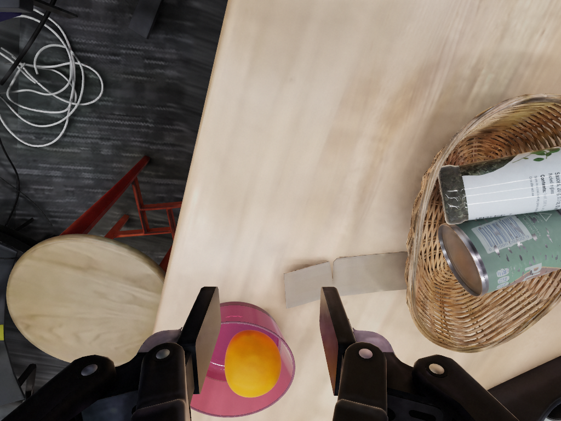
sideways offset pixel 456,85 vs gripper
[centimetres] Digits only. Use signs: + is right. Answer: 15.2
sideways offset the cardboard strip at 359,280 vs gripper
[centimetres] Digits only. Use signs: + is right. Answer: 8.6
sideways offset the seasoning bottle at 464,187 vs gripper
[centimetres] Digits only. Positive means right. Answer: 14.3
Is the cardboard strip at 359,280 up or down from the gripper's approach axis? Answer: down
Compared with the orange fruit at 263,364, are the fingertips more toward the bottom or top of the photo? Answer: top
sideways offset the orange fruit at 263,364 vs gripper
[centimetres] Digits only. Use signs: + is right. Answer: -1.1
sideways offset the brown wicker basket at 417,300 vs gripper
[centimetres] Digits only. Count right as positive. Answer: 13.6
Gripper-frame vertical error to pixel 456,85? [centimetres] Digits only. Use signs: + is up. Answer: 10.3
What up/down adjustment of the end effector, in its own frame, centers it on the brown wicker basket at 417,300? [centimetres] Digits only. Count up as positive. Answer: -9.1
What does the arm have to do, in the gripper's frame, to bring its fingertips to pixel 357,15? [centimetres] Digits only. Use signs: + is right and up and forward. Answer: 6.3, 15.1, 14.9
